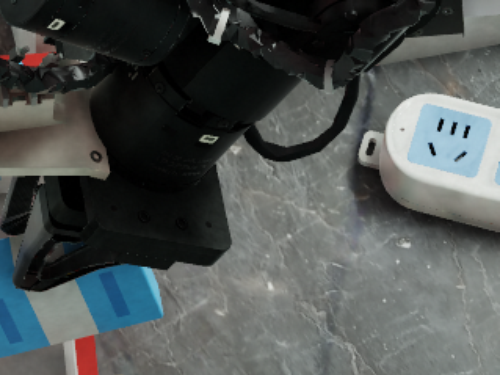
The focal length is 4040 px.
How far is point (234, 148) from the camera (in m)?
1.94
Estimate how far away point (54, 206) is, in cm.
162.2
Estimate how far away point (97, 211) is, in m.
1.60
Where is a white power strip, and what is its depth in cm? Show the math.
Location: (413, 162)
Opposite edges: (423, 213), (452, 97)
Span in pixels = √((452 − 423)² + (213 − 97)²) = 120 px
Physical span ≈ 5.7 cm
Depth = focal length × physical span ÷ span in pixels = 4040 × 5.7 ÷ 120 = 191.9 cm
